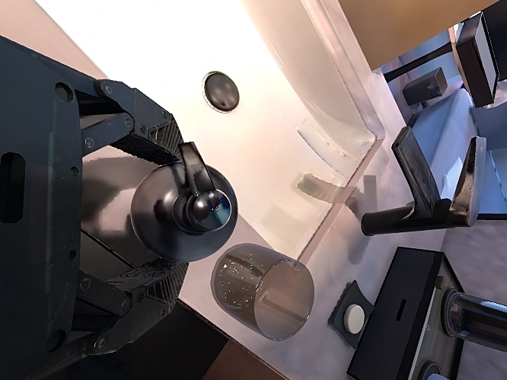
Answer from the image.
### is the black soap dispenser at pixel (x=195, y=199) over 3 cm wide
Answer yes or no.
Yes.

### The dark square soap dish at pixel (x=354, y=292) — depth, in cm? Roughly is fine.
39 cm.

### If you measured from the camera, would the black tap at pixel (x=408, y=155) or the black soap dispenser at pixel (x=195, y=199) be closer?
The black soap dispenser.

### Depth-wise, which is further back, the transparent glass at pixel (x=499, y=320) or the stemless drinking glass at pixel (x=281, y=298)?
The transparent glass.

